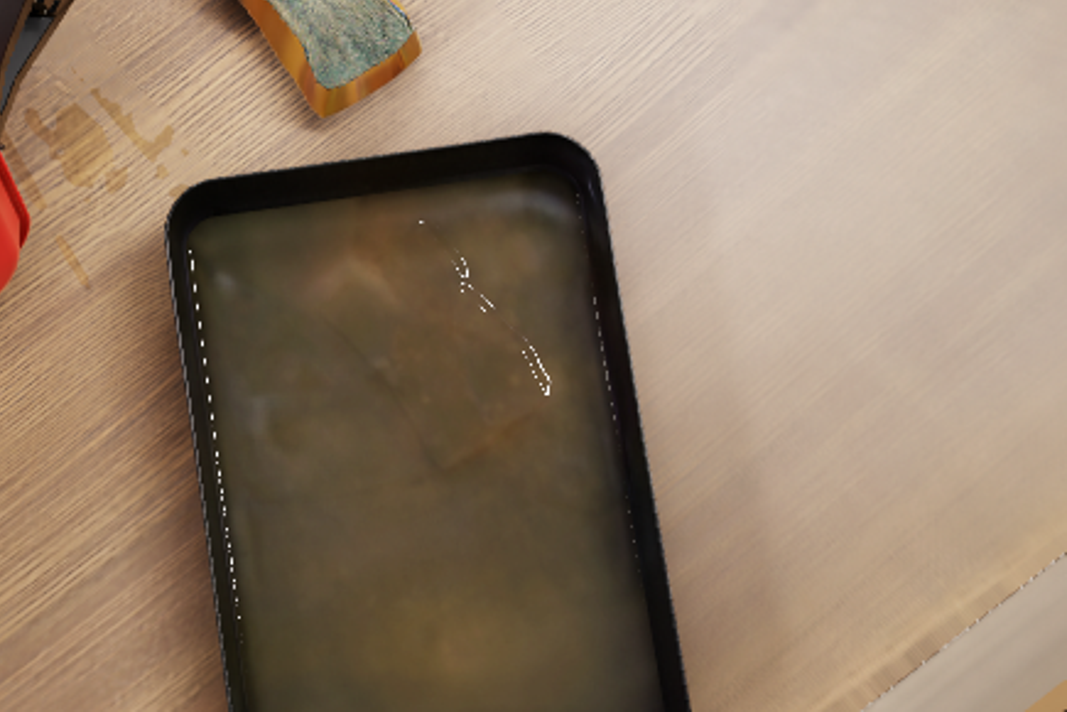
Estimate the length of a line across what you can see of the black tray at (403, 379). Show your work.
Real size ≈ 18.5 cm
Edges: (198, 480), (642, 417)
Size in pixels = √((642 − 198)² + (480 − 417)²) = 448 px
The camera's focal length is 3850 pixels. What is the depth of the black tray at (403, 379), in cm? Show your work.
Depth = focal length × real size ÷ size in pixels = 3850 × 18.5 ÷ 448 = 159.0 cm
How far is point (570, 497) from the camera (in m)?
1.604
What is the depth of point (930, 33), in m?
1.655
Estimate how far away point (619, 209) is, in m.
1.643
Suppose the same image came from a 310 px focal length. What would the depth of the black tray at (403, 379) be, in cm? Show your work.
Depth = focal length × real size ÷ size in pixels = 310 × 18.5 ÷ 448 = 12.8 cm
